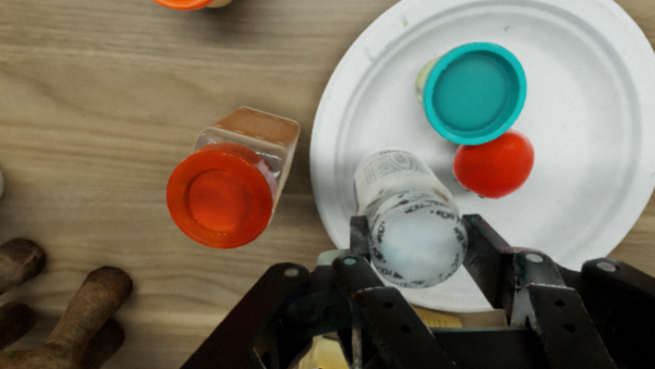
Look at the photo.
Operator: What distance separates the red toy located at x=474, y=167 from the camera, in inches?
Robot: It's roughly 8.6 in from the lens.
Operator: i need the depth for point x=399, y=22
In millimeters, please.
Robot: Close to 212 mm.
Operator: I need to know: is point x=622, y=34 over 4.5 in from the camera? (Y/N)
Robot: Y
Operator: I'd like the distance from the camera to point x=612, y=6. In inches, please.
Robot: Point x=612, y=6 sits about 8.2 in away.
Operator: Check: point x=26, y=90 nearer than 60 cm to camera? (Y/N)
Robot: Y
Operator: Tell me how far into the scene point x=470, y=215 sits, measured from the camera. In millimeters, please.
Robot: About 158 mm.
